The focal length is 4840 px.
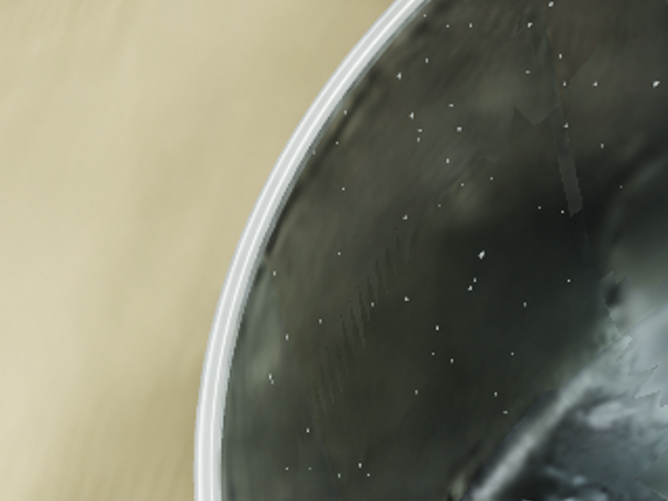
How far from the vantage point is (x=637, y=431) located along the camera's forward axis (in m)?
0.541

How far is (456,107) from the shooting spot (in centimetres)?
50.1

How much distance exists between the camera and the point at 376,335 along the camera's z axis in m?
0.507

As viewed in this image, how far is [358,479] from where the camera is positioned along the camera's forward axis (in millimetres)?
513

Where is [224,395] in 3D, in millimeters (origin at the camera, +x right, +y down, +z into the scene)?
(-11, 14, 473)

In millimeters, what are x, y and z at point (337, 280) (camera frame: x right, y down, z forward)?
(0, 3, 494)

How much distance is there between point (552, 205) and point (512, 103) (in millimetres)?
21

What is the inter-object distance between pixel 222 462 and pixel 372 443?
56mm

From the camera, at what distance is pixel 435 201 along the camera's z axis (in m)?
0.507

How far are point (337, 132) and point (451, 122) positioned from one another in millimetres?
23

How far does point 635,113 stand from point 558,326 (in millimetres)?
29

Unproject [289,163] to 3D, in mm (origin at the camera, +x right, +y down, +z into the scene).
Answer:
(-4, -9, 475)

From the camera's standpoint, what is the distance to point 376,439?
0.515 metres

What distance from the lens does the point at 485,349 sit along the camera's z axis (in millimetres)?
531

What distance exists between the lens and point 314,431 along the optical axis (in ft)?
1.630

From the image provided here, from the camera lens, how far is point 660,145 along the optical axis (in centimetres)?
53.1
